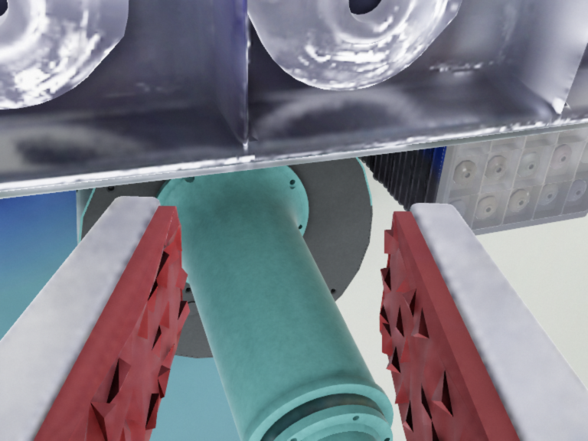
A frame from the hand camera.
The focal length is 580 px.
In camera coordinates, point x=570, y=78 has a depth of 5in.
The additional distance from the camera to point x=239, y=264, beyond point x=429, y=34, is 23in.
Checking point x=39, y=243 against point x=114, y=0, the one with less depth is point x=114, y=0.
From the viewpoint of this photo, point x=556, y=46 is 5in away.
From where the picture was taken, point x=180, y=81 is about 4in away.
